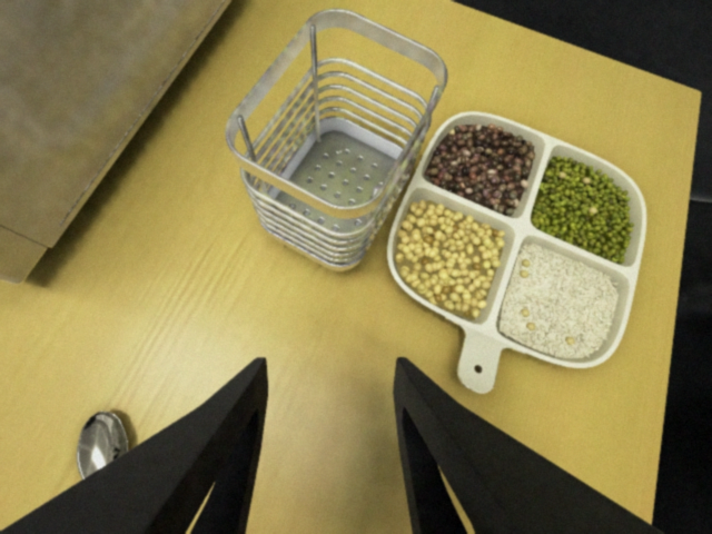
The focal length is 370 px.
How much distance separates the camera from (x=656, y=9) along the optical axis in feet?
1.245

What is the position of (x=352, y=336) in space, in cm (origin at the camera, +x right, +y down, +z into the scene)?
(-0.3, 4.5, 24.0)

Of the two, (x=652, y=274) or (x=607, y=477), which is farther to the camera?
(x=652, y=274)

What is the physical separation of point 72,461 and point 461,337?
241 mm

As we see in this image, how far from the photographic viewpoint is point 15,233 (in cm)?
19.8

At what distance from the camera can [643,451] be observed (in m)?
0.233

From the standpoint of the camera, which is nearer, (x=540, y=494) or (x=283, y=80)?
(x=540, y=494)

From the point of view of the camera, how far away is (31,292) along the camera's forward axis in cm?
23.4

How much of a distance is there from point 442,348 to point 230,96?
0.247m

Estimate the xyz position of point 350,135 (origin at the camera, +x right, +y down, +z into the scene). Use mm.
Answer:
(-4, -97, 272)

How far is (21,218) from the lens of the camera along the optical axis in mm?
198

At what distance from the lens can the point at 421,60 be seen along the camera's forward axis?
0.189 metres

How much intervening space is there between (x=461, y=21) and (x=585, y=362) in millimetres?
300

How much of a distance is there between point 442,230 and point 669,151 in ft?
0.708

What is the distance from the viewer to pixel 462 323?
228mm

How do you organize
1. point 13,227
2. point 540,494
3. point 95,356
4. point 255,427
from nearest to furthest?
point 540,494 → point 255,427 → point 13,227 → point 95,356

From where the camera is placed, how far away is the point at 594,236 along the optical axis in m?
0.260
